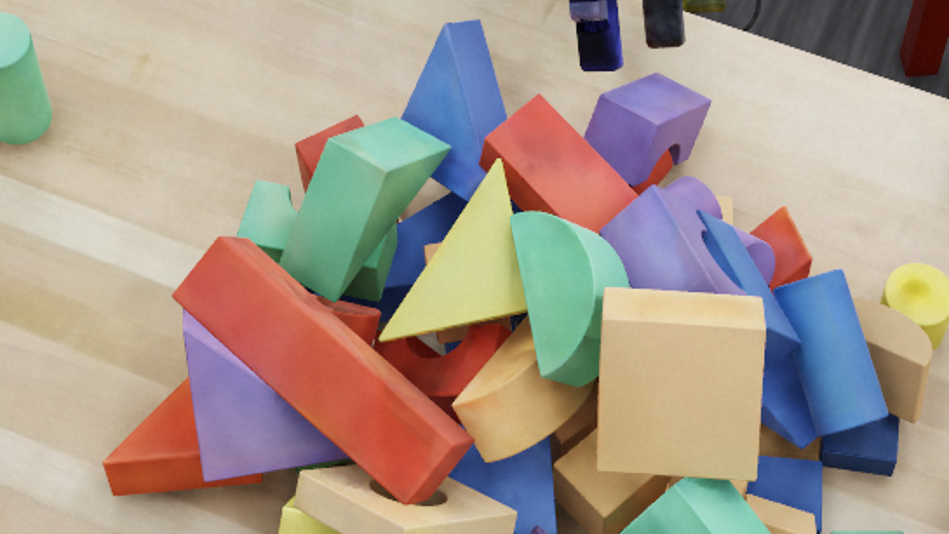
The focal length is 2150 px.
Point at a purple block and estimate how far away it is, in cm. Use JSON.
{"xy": [624, 127], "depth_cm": 113.0}
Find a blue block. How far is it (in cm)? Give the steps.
Pixel: (848, 387)
Edges: (807, 278), (854, 427)
Apparent size = √((854 - 807)² + (427 - 278)²) = 156 px
Physical size ≈ 7.4 cm
Distance from the camera = focal length · physical size / apparent size = 2150 · 7.4 / 156 = 102.0 cm
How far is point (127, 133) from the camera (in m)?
1.206
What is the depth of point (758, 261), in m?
1.101
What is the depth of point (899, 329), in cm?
108.4
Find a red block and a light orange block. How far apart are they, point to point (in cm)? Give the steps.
Red block: at (370, 435), depth ≈ 99.1 cm
Light orange block: at (685, 355), depth ≈ 96.7 cm
Gap in the image plane ≈ 14.9 cm
Depth gap = 99.1 - 96.7 = 2.4 cm
Total distance = √(gap in the image plane² + depth gap²) = √(14.9² + 2.4²) = 15.1 cm
